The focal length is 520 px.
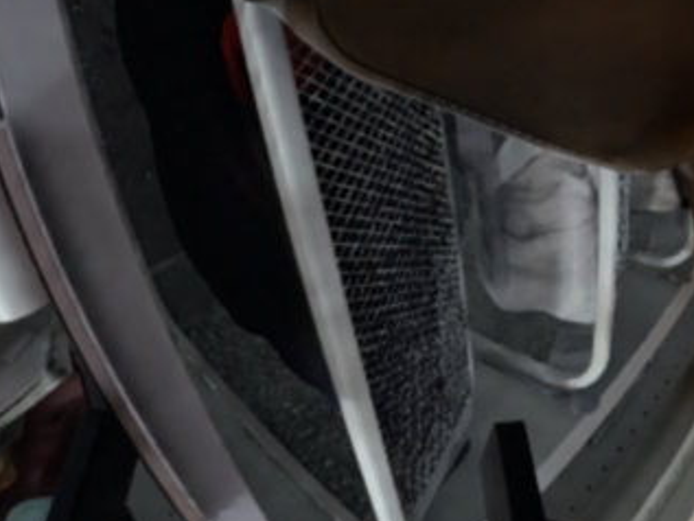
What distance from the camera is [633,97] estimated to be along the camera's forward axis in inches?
6.12

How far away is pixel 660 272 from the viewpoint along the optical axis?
459 mm

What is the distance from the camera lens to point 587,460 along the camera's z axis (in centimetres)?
51.6

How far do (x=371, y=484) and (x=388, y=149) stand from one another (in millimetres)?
140

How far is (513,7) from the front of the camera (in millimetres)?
106

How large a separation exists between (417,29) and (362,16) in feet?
0.05

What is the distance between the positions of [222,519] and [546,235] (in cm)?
28.5

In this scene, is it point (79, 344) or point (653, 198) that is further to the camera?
point (653, 198)

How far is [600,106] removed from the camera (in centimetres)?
15.9

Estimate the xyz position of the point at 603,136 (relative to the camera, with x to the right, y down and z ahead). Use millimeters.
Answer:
(100, -46, 182)

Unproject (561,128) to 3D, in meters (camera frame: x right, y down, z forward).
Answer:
(0.076, -0.045, 0.170)

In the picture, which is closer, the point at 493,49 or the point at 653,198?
the point at 493,49

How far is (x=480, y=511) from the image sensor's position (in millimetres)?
306

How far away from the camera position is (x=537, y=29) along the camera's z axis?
11.6 cm

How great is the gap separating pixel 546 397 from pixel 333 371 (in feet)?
0.85

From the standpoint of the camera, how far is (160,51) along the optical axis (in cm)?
32.1

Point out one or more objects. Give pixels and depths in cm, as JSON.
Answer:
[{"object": "basket drawer", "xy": [174, 290], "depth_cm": 55.8}, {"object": "brown shirt", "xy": [7, 473], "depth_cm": 25.1}]
